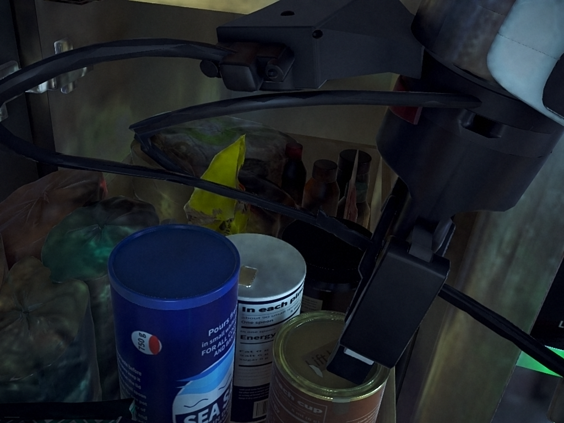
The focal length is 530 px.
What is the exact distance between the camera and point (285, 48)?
0.176 metres

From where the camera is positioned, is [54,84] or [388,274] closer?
[388,274]

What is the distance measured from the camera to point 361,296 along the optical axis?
0.233 metres

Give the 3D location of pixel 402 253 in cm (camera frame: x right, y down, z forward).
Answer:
(4.9, 1.7, 21.4)

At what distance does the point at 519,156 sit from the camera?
218mm

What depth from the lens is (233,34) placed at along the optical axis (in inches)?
7.23

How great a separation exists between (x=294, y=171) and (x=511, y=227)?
13.53 inches

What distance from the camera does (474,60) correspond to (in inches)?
7.76

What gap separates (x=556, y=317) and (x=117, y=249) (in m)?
0.293

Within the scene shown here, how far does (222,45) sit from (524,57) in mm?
104

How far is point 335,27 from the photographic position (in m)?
0.187

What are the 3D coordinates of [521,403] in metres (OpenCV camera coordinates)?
(0.258, 0.207, 0.572)

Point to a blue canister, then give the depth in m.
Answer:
[174,332], 0.283 m

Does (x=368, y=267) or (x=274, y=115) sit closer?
(x=368, y=267)

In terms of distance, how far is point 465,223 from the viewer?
1.260 ft

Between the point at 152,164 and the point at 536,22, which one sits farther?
the point at 152,164

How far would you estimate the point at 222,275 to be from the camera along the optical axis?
0.972 ft

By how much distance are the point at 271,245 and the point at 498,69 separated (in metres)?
0.265
